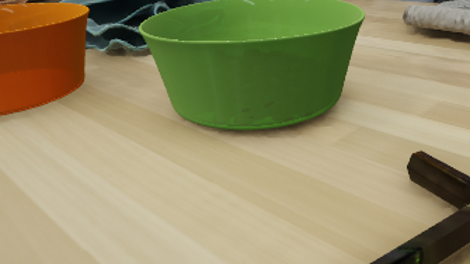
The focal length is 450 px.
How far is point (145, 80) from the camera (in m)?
0.309
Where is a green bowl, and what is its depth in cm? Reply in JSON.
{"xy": [314, 38], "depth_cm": 19.6}
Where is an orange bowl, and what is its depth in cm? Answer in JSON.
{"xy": [37, 72], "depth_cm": 25.5}
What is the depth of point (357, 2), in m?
0.561
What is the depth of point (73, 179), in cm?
18.8
